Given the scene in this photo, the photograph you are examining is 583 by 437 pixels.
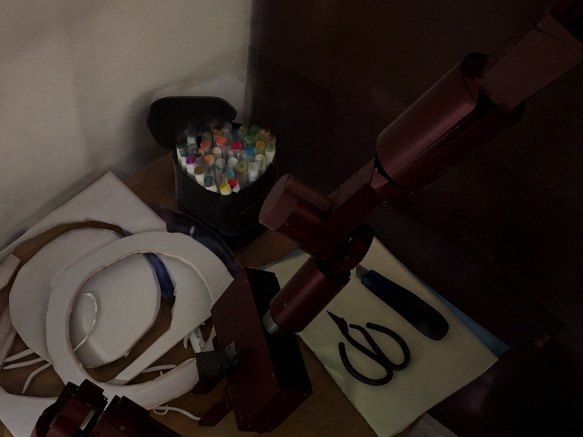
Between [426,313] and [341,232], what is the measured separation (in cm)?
39.1

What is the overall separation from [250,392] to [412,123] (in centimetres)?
35.5

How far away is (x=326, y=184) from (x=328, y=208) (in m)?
0.624

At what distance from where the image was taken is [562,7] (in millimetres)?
412

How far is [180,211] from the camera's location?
1066 mm

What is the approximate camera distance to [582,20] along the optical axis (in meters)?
0.438

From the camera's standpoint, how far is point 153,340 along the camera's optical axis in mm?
931

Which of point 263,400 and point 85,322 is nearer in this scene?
point 263,400

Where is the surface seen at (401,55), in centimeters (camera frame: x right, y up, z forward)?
(15.9, 23.7, 99.8)

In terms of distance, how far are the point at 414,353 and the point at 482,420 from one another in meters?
0.462

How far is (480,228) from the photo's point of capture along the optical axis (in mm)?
1071

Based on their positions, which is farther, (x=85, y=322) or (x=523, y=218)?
(x=523, y=218)

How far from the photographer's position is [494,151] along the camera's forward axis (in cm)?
97.8

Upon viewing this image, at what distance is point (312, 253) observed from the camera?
2.143 ft

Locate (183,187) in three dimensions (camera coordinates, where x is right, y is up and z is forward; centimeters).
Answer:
(-15.9, 4.6, 100.6)

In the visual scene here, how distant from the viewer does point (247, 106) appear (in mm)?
1291
